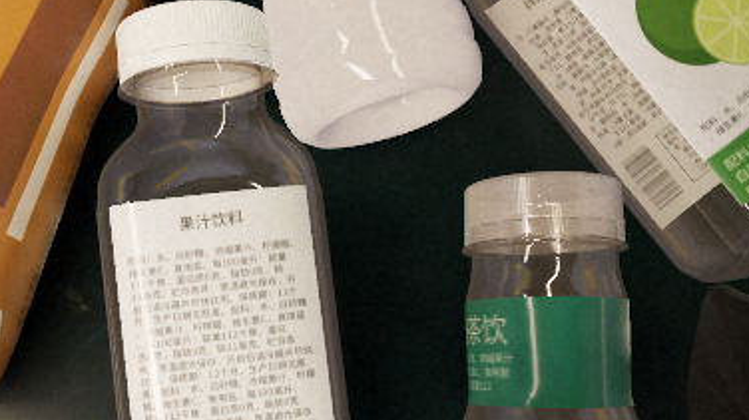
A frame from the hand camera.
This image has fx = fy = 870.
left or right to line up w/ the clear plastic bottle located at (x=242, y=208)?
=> Left.
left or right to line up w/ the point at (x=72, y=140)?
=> Left.
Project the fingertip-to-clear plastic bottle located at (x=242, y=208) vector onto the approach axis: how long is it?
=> 10.4 cm.
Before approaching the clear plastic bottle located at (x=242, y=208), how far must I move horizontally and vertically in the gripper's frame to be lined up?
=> 2.0 cm left / 2.9 cm down.
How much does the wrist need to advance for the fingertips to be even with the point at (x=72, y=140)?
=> 13.5 cm.
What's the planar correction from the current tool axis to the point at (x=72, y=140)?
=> 6.5 cm left / 2.3 cm down.
